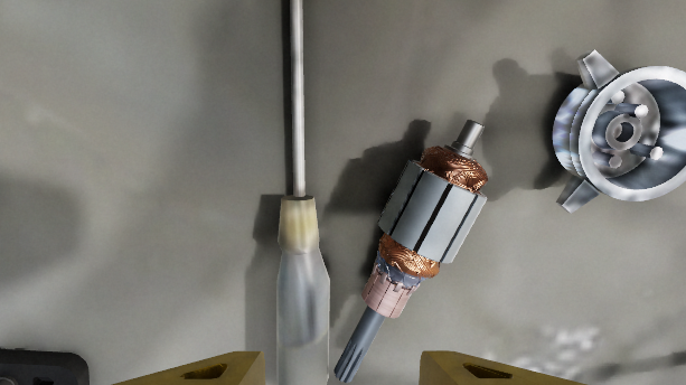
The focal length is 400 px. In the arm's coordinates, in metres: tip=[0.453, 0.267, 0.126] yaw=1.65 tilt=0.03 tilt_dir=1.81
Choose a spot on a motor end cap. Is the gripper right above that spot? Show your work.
Motor end cap: pixel (645, 123)
Going straight down, the gripper lands at: (323, 188)
Offset right in the picture ~ 0.150 m
Offset up in the picture ~ 0.033 m
Picture right, in the arm's axes = (cos(yaw), sin(yaw)) = (cos(1.65), sin(1.65)) = (-0.079, 0.997)
Picture up, in the arm's axes = (-sin(yaw), cos(yaw)) = (-0.997, -0.079)
Move = offset right * picture right + offset up * picture up = 0.150 * (-0.079, 0.997) + 0.033 * (-0.997, -0.079) = (-0.045, 0.147) m
Goal = tip + move = (0.453, 0.267) + (-0.045, 0.147) = (0.408, 0.414) m
Distance to move = sqrt((-0.045)**2 + 0.147**2) = 0.154 m
Lined up (within 0.02 m)? 0.154 >= 0.02, so no
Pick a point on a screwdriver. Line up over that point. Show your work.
Screwdriver: pixel (299, 325)
Going straight down, the gripper lands at: (323, 188)
Offset right in the picture ~ -0.012 m
Offset up in the picture ~ -0.057 m
Picture right, in the arm's axes = (cos(yaw), sin(yaw)) = (cos(1.65), sin(1.65)) = (-0.079, 0.997)
Picture up, in the arm's axes = (-sin(yaw), cos(yaw)) = (-0.997, -0.079)
Move = offset right * picture right + offset up * picture up = -0.012 * (-0.079, 0.997) + (-0.057) * (-0.997, -0.079) = (0.058, -0.007) m
Goal = tip + move = (0.453, 0.267) + (0.058, -0.007) = (0.511, 0.260) m
Distance to move = sqrt(0.058**2 + (-0.007)**2) = 0.058 m
Already lined up (within 0.02 m)? 0.058 >= 0.02, so no
